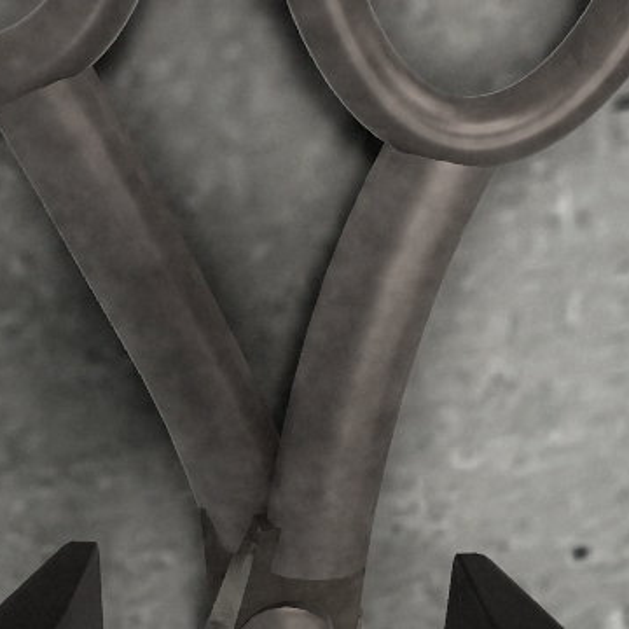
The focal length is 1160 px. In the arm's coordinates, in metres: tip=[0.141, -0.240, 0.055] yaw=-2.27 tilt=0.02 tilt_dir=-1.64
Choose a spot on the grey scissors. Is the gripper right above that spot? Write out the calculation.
Grey scissors: at (131, 248)
Where the gripper would land: (272, 537)
Gap right in the picture ≈ -0.015 m
Gap up in the picture ≈ 0.033 m
Picture right, in the arm's axes = (cos(yaw), sin(yaw)) = (cos(-2.27), sin(-2.27)) = (-0.644, -0.765)
Picture up, in the arm's axes = (-sin(yaw), cos(yaw)) = (0.765, -0.644)
Move = gap right × picture right + gap up × picture up = -0.015 × (-0.644, -0.765) + 0.033 × (0.765, -0.644) = (0.035, -0.010) m
Goal = tip + move = (0.141, -0.240) + (0.035, -0.010) = (0.176, -0.250) m
Length of the move = √(0.035² + (-0.010)²) = 0.036 m
Lined up (within 0.02 m)? 0.036 ≥ 0.02, so no
